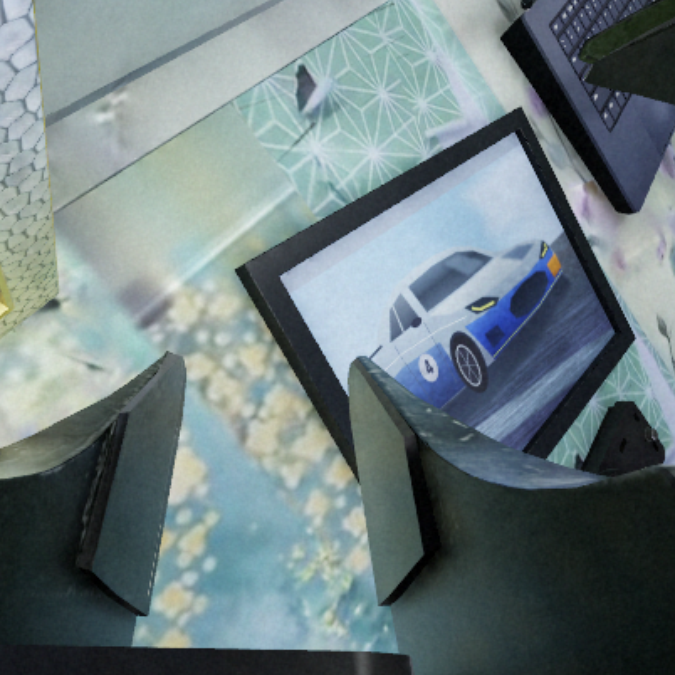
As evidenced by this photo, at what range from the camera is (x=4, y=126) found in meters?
0.097

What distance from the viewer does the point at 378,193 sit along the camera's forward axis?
336mm

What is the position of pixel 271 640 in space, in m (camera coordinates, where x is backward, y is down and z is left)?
(-0.264, 0.163, 0.038)

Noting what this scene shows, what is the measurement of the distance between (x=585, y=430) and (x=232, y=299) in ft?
1.116

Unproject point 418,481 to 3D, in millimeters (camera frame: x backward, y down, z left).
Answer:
(-88, 25, -13)

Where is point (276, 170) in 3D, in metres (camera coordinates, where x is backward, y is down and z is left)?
(-0.307, -0.108, 0.042)

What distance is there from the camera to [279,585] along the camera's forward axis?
0.889 ft

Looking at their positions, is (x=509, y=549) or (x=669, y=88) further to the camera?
(x=669, y=88)

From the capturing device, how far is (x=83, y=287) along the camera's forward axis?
22.8 centimetres

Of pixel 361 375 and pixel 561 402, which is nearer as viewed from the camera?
pixel 361 375

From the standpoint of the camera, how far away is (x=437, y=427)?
94mm

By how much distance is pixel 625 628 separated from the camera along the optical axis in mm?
43

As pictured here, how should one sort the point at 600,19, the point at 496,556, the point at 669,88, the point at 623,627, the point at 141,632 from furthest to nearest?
the point at 600,19
the point at 669,88
the point at 141,632
the point at 496,556
the point at 623,627

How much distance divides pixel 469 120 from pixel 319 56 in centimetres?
15.2

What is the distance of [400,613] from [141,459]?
0.066 m

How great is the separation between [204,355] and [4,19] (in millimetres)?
197

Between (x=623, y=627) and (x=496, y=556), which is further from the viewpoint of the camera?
(x=496, y=556)

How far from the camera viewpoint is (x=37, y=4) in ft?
0.477

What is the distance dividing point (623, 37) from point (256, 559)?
40.9 cm

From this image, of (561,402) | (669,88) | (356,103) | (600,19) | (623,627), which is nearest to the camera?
(623,627)

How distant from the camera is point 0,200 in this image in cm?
12.0

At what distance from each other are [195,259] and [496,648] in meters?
0.239

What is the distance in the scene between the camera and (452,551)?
0.078 m
